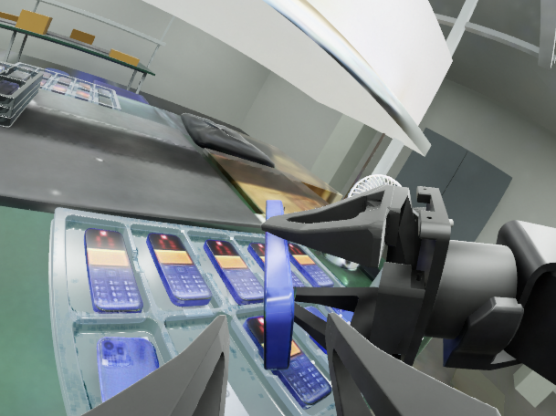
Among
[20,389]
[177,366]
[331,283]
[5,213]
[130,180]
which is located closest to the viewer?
[177,366]

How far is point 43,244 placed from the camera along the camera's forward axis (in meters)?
0.24

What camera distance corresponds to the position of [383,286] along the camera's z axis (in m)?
0.12

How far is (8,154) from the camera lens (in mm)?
290

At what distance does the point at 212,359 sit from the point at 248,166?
3.048 ft

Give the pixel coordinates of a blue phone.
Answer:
(109, 251)

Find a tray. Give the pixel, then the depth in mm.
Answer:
(64,86), 718 mm

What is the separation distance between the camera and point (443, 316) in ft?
0.37

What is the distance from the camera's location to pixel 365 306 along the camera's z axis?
17.4cm

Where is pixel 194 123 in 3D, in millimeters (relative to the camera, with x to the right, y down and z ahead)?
(-349, -353, 1108)

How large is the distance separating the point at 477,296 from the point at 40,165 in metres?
0.53

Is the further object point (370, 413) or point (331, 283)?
point (331, 283)

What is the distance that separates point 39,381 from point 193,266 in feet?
0.77

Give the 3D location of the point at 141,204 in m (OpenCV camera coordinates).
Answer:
(-0.215, -0.005, 0.408)

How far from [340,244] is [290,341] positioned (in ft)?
0.16

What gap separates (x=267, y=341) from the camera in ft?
0.37

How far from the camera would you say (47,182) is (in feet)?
1.01

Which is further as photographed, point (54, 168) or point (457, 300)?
point (54, 168)

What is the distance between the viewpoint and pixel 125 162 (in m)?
0.50
